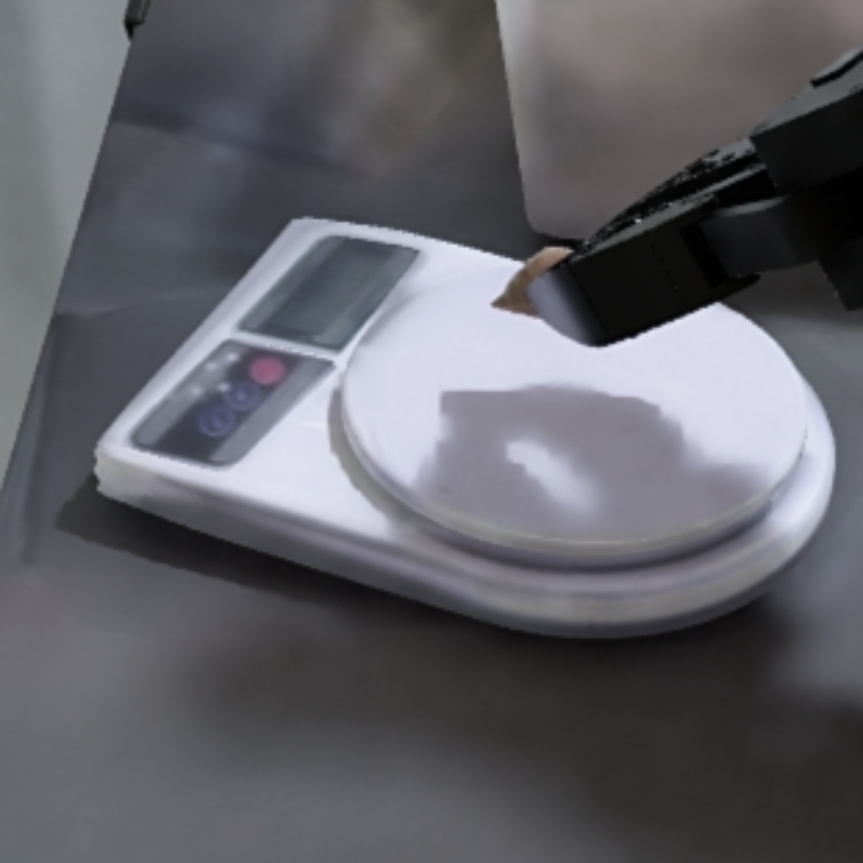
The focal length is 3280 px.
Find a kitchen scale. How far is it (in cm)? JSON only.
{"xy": [489, 517], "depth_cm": 95.7}
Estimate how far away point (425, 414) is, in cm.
99.9
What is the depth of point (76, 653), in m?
0.967
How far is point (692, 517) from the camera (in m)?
0.955
